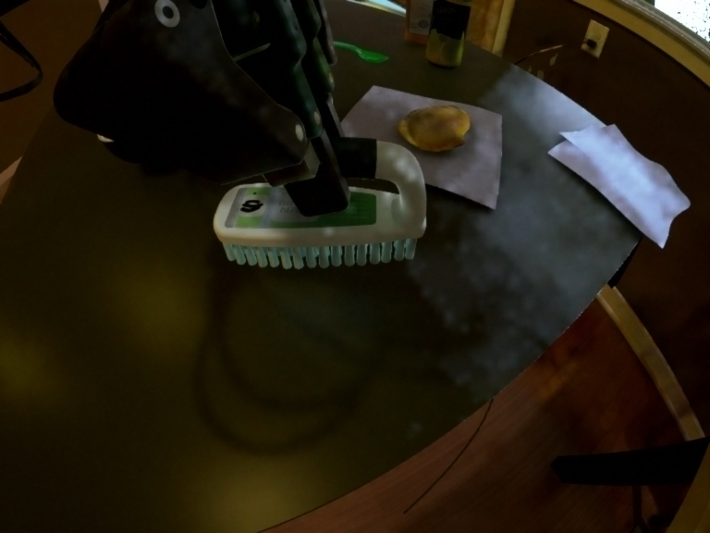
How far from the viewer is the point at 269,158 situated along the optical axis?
6.9 cm

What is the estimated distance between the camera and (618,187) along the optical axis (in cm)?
25.7

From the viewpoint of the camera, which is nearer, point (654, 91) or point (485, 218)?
point (485, 218)

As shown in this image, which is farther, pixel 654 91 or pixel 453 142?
pixel 654 91

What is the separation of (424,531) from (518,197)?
878 millimetres

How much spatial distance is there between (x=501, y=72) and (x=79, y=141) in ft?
2.31

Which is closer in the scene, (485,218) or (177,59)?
(177,59)

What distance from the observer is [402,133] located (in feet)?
0.91

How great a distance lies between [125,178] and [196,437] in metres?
0.28

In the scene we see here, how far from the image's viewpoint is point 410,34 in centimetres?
45.0

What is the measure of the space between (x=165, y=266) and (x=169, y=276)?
0.01 meters

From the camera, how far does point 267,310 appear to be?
7.54 inches

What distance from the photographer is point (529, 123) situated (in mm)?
328

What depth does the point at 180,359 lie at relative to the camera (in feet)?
0.56

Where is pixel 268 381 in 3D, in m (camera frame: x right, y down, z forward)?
(-0.050, 0.066, 0.167)

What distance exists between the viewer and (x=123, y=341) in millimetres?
174

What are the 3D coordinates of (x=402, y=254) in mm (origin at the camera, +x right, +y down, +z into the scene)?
(25, -6, 161)
